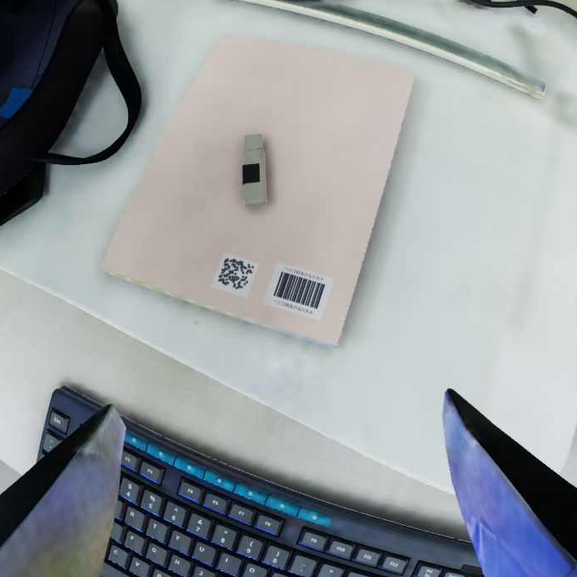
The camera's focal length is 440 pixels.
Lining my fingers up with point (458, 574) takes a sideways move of 11.1 cm to the right.
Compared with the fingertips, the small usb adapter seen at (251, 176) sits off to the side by 2.4 cm to the left.
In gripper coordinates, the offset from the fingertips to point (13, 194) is 22.2 cm to the left, 0.6 cm up and 21.4 cm forward.
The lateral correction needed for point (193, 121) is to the left.
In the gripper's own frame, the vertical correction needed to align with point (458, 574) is 21.1 cm down.
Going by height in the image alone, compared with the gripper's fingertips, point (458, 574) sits lower.
